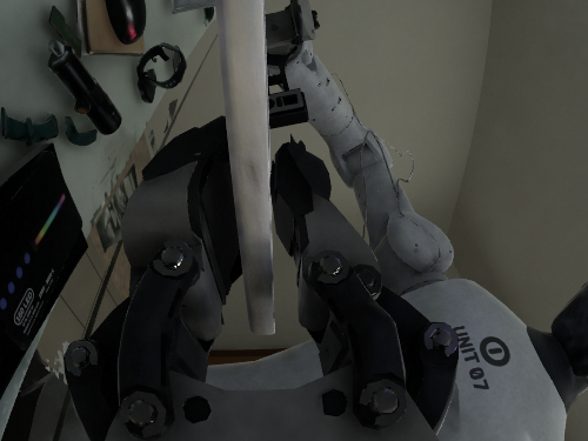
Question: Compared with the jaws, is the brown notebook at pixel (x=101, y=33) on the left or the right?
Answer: left

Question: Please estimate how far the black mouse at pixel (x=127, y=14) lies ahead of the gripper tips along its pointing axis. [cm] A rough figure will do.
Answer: approx. 27 cm

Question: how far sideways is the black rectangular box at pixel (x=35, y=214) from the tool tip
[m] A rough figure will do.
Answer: left by 0.14 m

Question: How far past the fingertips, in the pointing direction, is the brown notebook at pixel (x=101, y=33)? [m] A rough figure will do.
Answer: approx. 0.24 m

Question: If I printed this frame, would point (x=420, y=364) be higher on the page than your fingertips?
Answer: no

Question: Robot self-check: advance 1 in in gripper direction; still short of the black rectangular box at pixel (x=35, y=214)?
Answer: yes

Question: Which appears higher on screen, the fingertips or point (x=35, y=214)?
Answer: the fingertips

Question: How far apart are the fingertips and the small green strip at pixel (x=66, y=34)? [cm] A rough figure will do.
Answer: approx. 25 cm

